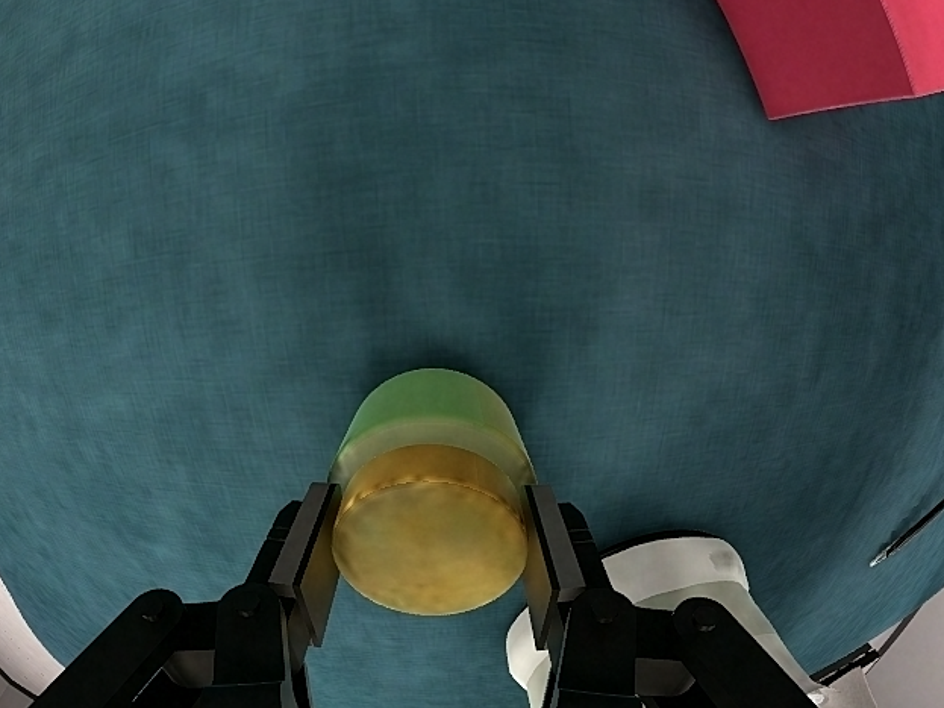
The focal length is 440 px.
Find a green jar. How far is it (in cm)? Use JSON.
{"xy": [376, 429], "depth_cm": 10.3}
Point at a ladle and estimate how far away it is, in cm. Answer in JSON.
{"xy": [879, 557], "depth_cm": 19.6}
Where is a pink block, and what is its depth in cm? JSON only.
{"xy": [799, 18], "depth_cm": 7.1}
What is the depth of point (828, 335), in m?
0.142
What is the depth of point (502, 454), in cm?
10.4
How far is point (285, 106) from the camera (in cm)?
11.6
